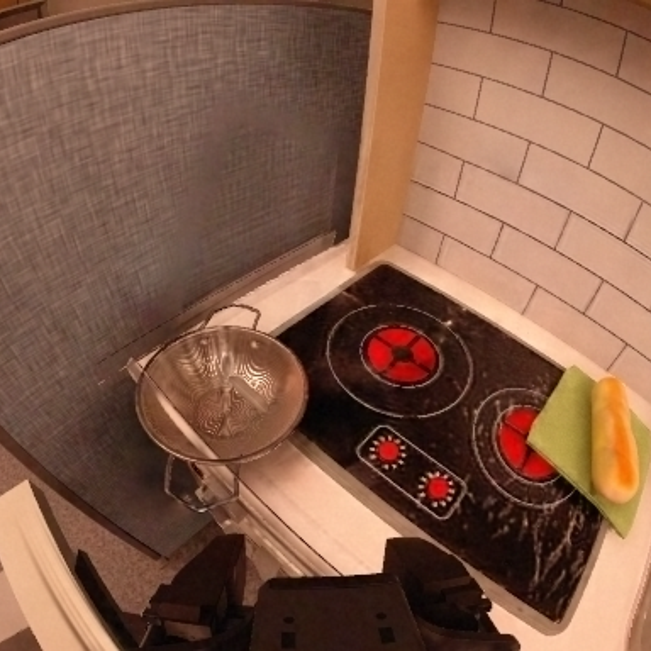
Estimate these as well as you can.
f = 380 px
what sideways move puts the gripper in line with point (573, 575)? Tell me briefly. Approximately 15.6 cm to the right.
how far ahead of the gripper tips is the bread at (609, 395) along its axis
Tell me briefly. Looks like 7.5 cm.
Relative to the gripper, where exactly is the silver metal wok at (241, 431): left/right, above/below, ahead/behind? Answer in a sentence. The silver metal wok is 4.0 cm to the left, 2.4 cm up and 9.5 cm forward.
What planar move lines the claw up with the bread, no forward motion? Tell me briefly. I'd say 21.5 cm to the right and 3.8 cm up.
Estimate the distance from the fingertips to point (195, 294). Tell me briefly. It's 30.0 cm.
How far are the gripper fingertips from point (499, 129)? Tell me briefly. About 30.6 cm.
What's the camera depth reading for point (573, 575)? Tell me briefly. 14.5 cm from the camera.
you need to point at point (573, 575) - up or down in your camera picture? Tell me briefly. Head down to aim at point (573, 575).
